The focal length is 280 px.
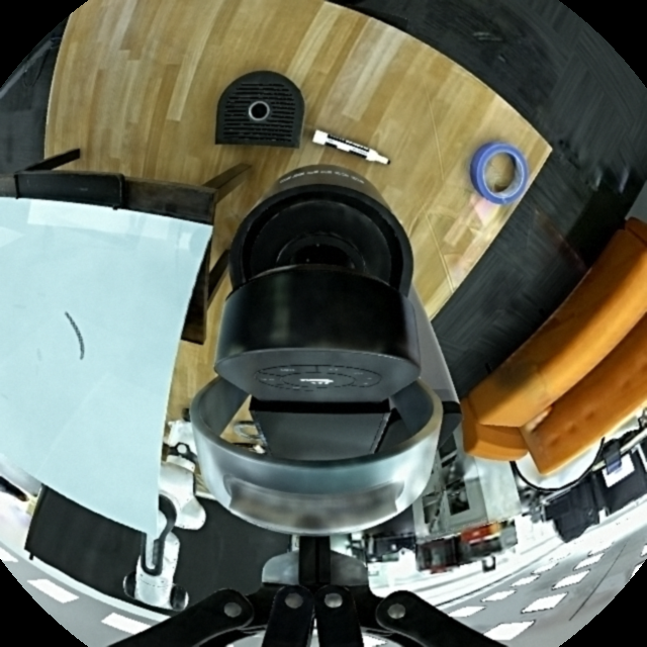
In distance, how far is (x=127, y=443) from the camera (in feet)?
0.591

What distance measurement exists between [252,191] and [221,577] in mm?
2050

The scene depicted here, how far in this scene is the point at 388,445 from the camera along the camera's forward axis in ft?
0.872

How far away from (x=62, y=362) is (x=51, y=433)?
0.076 m

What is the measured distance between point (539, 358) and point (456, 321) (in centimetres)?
57.2

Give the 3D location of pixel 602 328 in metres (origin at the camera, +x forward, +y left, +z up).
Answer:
(0.970, -1.545, -0.025)

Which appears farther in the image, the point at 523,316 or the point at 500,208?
the point at 523,316

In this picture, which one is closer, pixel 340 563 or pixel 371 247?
pixel 340 563

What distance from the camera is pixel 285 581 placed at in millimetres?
61

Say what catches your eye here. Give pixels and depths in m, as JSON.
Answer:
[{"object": "whiteboard", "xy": [73, 241], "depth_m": 0.182}, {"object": "pen", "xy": [330, 141], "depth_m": 0.321}, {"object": "coffee machine drip tray", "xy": [274, 118], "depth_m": 0.289}, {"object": "blue tape roll", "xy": [484, 152], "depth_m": 0.304}]

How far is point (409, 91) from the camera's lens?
10.88 inches

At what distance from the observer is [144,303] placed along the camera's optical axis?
197 millimetres

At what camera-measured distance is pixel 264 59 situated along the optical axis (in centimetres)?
24.7

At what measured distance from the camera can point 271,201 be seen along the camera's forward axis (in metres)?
0.140

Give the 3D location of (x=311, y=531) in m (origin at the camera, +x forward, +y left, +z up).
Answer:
(0.062, 0.003, -0.059)

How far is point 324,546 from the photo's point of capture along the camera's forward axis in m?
0.073

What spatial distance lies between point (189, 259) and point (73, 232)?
0.142 meters

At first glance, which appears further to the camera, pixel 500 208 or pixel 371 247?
pixel 500 208
